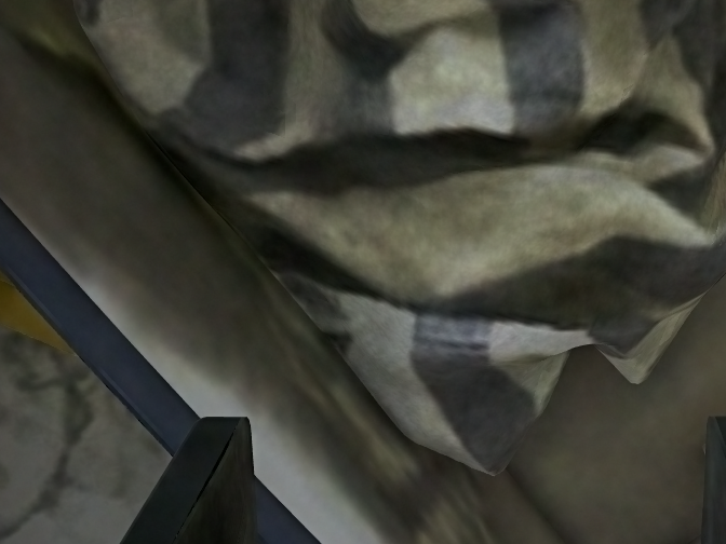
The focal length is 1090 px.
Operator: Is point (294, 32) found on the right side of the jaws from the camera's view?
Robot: Nope.
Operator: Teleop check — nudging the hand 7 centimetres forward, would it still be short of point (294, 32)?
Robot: Yep.
